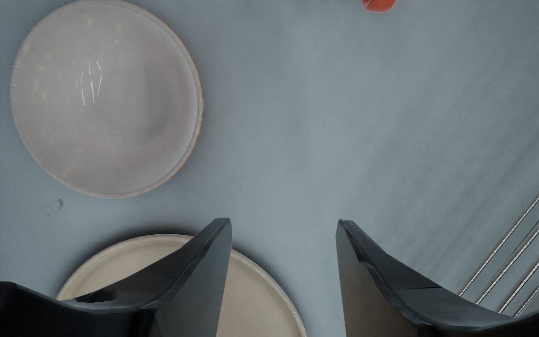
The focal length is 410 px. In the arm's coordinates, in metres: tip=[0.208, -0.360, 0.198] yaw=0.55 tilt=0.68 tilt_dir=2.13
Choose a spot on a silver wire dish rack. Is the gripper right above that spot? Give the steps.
Silver wire dish rack: pixel (490, 256)
Going straight down, the gripper lands at: (288, 155)
Error right in the picture: about 0.137 m
Error up in the picture: about -0.064 m
Picture right, in the arm's axes = (cos(yaw), sin(yaw)) = (cos(0.55), sin(0.55)) = (0.853, 0.523)
Picture up, in the arm's axes = (-sin(yaw), cos(yaw)) = (-0.523, 0.853)
Move = error right * picture right + error up * picture up = 0.137 * (0.853, 0.523) + (-0.064) * (-0.523, 0.853) = (0.150, 0.017) m
New position = tip + move = (0.208, -0.360) + (0.150, 0.017) = (0.358, -0.343) m
Length of the move = sqrt(0.150^2 + 0.017^2) = 0.151 m
Lined up (within 0.02 m)? 0.151 >= 0.02, so no
